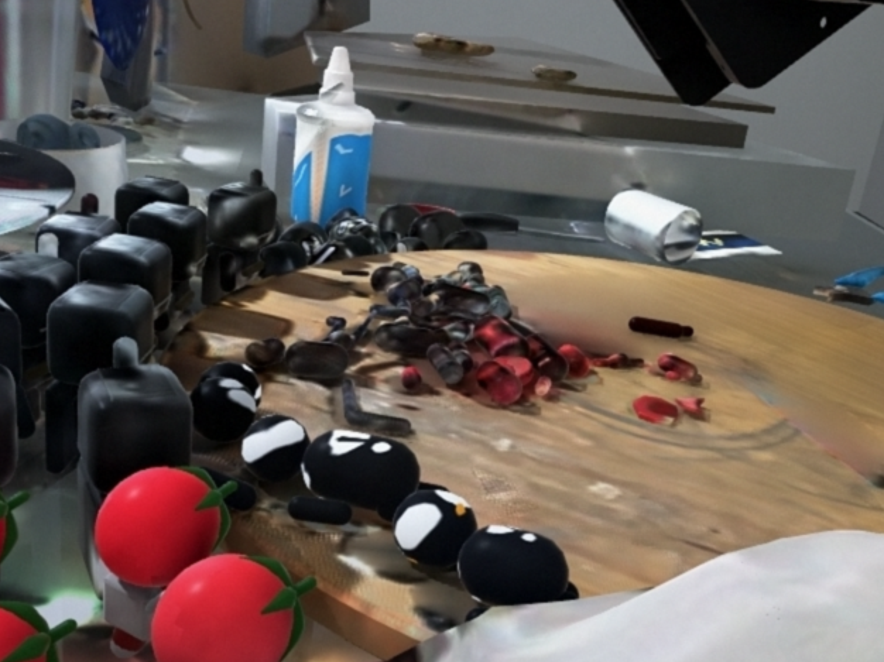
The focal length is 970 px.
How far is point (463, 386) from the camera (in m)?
0.364
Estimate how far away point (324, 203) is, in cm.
58.0
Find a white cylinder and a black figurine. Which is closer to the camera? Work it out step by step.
White cylinder: at (644, 220), depth ≈ 61.2 cm
Black figurine: at (377, 477), depth ≈ 26.6 cm
Comparison: 26.6 < 61.2
Closer to the camera: black figurine
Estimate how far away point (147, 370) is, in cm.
25.0
